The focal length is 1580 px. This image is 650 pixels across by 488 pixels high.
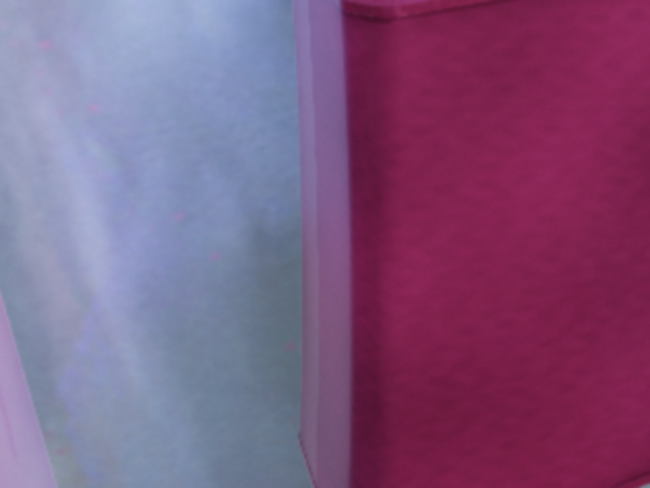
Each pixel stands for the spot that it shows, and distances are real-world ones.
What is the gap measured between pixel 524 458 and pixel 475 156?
5.6cm

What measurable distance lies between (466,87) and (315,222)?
0.04m

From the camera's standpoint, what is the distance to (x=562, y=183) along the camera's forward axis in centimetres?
23.7

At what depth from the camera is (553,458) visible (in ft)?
0.85

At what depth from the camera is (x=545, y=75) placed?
22.7cm

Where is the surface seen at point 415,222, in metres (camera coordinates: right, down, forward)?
(0.013, -0.003, 0.226)

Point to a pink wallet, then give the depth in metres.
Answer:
[535, 183], 0.235 metres

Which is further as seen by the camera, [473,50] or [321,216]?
[321,216]

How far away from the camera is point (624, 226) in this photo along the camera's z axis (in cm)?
24.8

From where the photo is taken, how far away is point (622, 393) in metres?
0.26

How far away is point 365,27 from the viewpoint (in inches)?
8.33

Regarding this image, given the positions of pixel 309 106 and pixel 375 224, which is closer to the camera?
pixel 375 224

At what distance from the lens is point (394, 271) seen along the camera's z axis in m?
0.23

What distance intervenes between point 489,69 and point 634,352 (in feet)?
0.21

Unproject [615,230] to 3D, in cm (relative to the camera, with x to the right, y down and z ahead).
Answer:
(4.6, -0.2, 24.7)

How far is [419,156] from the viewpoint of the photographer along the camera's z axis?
0.727ft

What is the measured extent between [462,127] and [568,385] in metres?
0.05
